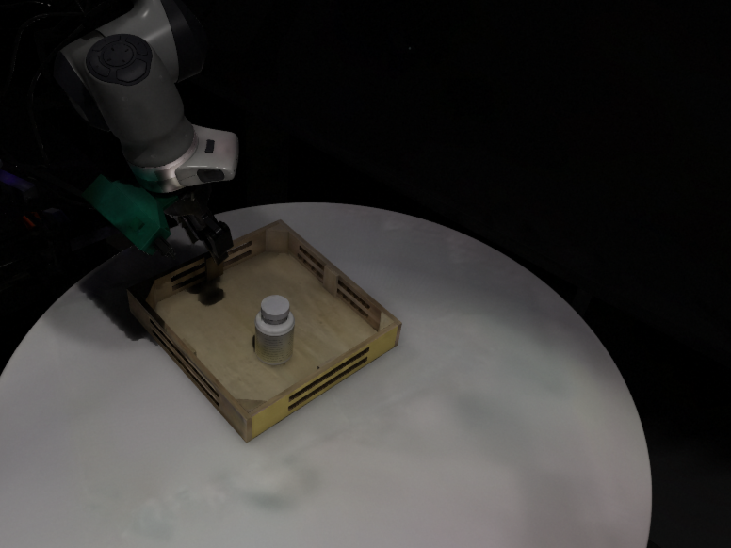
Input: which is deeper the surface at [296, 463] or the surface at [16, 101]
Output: the surface at [16, 101]
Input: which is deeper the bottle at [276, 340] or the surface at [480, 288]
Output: the surface at [480, 288]
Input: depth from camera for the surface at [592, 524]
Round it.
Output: 37 in
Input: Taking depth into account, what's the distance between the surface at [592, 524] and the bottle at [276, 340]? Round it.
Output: 19 in
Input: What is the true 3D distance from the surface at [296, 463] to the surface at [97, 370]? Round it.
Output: 12 in
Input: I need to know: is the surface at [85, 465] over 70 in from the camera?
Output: no
